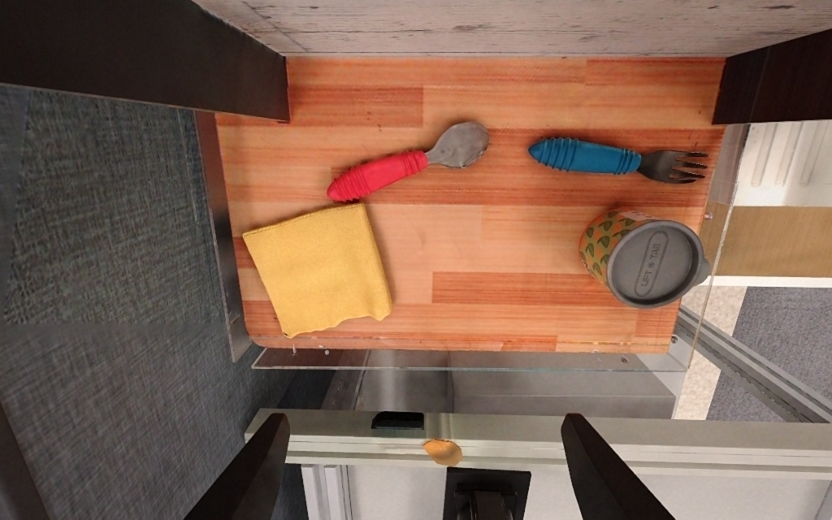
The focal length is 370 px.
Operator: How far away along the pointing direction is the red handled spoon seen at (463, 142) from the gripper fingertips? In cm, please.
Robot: 21.4
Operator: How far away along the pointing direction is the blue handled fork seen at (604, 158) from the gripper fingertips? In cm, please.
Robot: 20.4
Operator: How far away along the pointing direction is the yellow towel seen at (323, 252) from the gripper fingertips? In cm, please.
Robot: 19.6
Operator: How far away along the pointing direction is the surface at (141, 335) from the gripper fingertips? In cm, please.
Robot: 11.6
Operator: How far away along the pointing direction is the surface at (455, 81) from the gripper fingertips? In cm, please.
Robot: 23.9
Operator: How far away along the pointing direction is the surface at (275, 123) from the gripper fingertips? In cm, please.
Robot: 23.5
